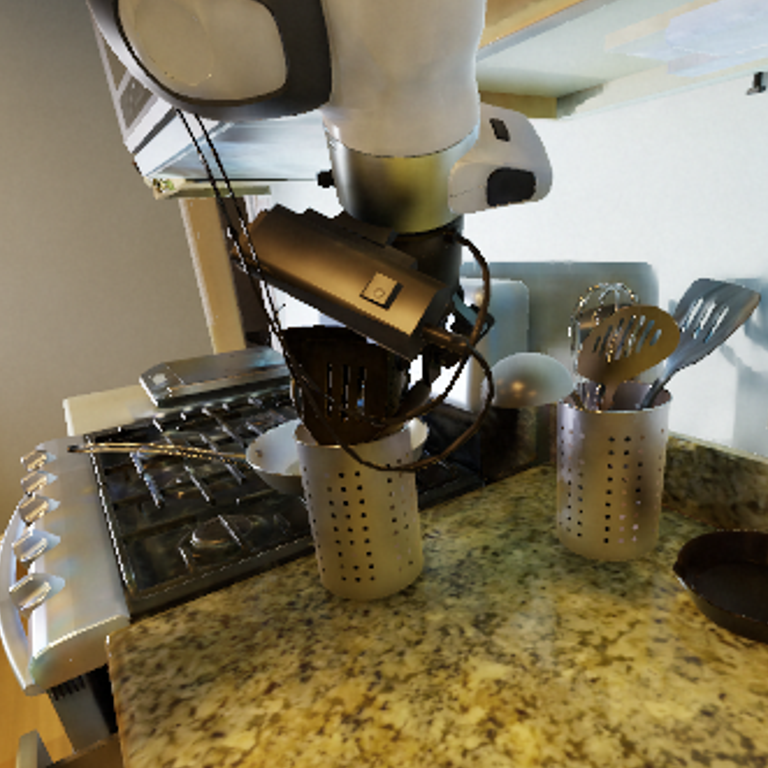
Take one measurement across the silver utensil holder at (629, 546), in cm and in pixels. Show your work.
Real span ≈ 11.2 cm
Edge pixels: (557, 471), (663, 471)
Span in the image = 663 - 557 = 106 px
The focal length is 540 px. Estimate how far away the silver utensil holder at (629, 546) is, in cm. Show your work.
Distance from the camera = focal length · real span / span in the image = 540 · 11.2 / 106 = 57.1 cm
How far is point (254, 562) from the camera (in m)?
0.643
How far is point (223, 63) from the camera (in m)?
0.237
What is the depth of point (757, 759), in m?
0.381
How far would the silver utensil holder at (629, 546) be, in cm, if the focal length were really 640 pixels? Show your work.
Distance from the camera = focal length · real span / span in the image = 640 · 11.2 / 106 = 67.6 cm
